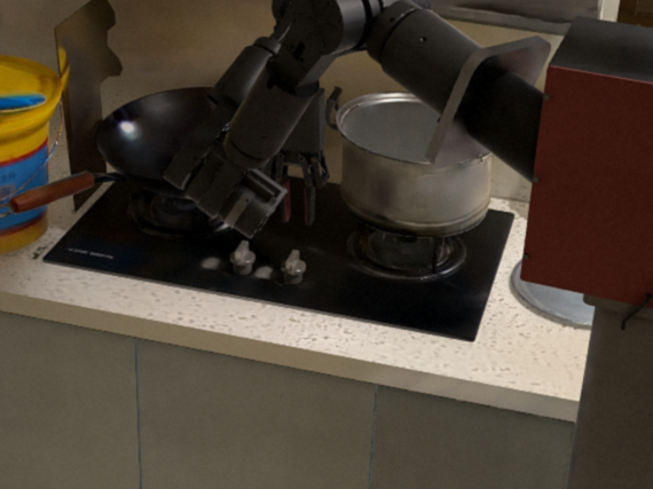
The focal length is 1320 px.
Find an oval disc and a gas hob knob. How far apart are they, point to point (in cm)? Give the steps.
Oval disc: at (6, 102), depth ≈ 207.9 cm
Gas hob knob: at (298, 267), depth ≈ 214.9 cm
Difference in the image plane ≈ 52.8 cm
Depth difference = 214.9 - 207.9 = 7.0 cm
Distance = √(difference in the image plane² + depth difference²) = √(52.8² + 7.0²) = 53.3 cm
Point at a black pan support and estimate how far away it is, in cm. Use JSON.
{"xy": [359, 226], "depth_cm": 218.6}
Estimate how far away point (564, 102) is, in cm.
139.4
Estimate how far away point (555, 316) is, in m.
2.102
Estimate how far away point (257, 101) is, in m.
1.648
